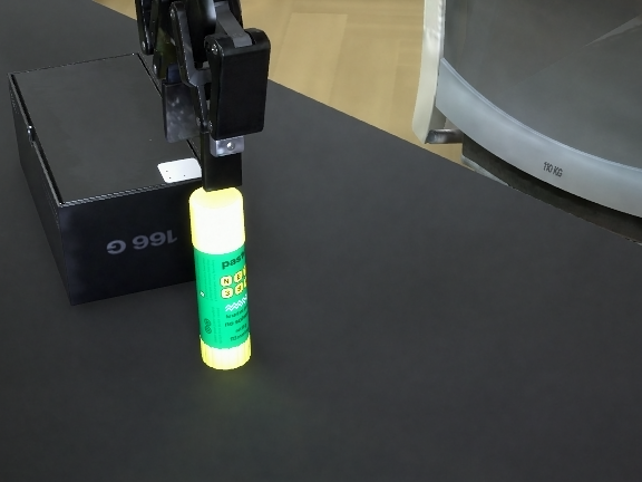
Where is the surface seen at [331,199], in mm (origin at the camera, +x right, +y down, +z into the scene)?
(8, -30, 1041)

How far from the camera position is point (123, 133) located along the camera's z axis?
38.29 inches

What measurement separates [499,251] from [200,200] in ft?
0.810

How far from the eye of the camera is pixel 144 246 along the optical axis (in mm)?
930

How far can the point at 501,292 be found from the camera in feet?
3.080

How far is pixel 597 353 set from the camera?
88.3cm

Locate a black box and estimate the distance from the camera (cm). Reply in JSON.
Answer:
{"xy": [115, 262], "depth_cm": 92.9}

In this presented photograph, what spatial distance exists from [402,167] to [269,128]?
0.394ft

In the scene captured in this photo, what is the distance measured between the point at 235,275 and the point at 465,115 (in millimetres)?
908

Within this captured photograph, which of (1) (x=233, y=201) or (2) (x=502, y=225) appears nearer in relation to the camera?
(1) (x=233, y=201)

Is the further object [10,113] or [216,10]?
[10,113]

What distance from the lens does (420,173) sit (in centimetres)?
106.9

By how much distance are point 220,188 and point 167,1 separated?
0.103m

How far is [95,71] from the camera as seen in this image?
3.451ft

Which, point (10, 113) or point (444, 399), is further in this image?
point (10, 113)

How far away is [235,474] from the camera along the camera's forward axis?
0.798 metres

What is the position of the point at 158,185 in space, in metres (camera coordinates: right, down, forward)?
(-0.102, -0.035, 0.915)

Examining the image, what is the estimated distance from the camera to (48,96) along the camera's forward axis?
1.020 m
